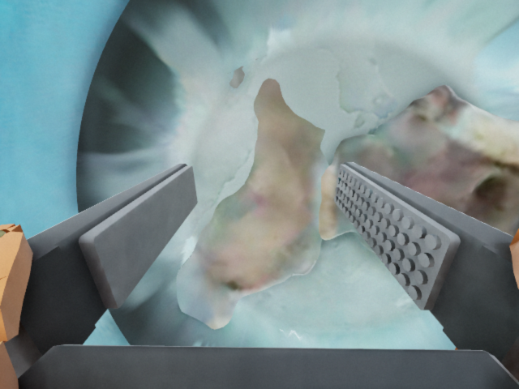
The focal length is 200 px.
How far does the point at [315, 235] sit from the gripper fingertips? No need to be exact. -> 0.07 meters
distance from fingertips to the point at [165, 127]? No need to be exact. -> 0.07 meters
Tell me the along-axis distance from the gripper's tips to the point at [281, 254]. No need to be exact. -> 0.02 meters
Tell me how to nudge the arm so it's aiming right at the point at [281, 254]. No need to be exact. -> 0.01 meters to the right, 0.06 meters down
